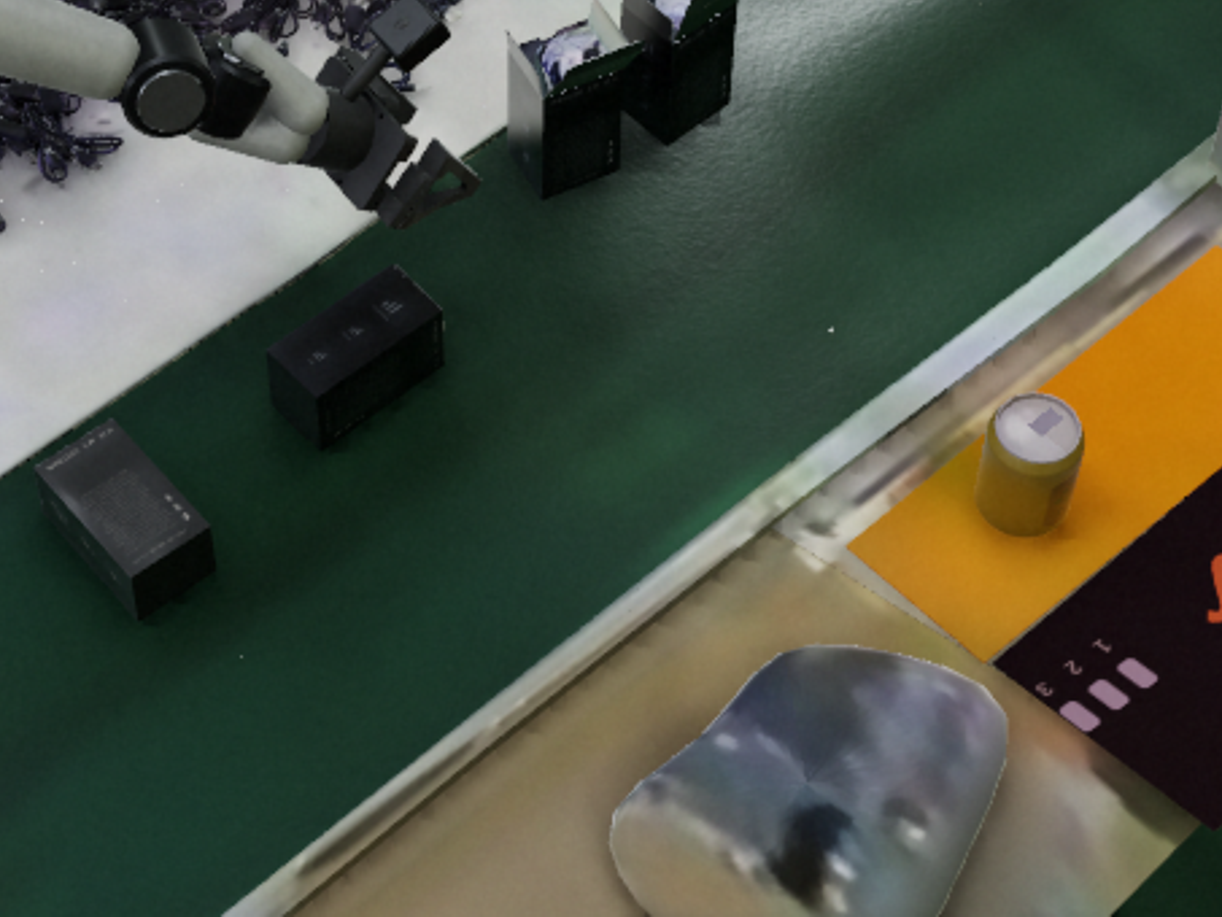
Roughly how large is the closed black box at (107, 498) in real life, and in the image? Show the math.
Real size ≈ 13.2 cm
Opposite edges: (63, 447), (188, 590)
Apparent size = √((188 - 63)² + (590 - 447)²) = 190 px
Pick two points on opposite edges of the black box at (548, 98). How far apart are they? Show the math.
Real size ≈ 8.8 cm
Opposite edges: (507, 99), (622, 97)
Apparent size = √((622 - 507)² + (99 - 97)²) = 115 px
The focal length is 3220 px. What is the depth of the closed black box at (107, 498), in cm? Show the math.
Distance = focal length × real size / apparent size = 3220 × 13.2 / 190 = 223.7 cm
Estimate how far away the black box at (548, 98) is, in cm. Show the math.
Distance = focal length × real size / apparent size = 3220 × 8.8 / 115 = 246.4 cm
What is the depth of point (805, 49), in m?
2.526
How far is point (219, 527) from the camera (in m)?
2.262
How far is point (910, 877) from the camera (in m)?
2.033
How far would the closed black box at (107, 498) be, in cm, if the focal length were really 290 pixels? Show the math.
Distance = focal length × real size / apparent size = 290 × 13.2 / 190 = 20.1 cm
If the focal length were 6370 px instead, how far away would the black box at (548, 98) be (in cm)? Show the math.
Distance = focal length × real size / apparent size = 6370 × 8.8 / 115 = 487.4 cm
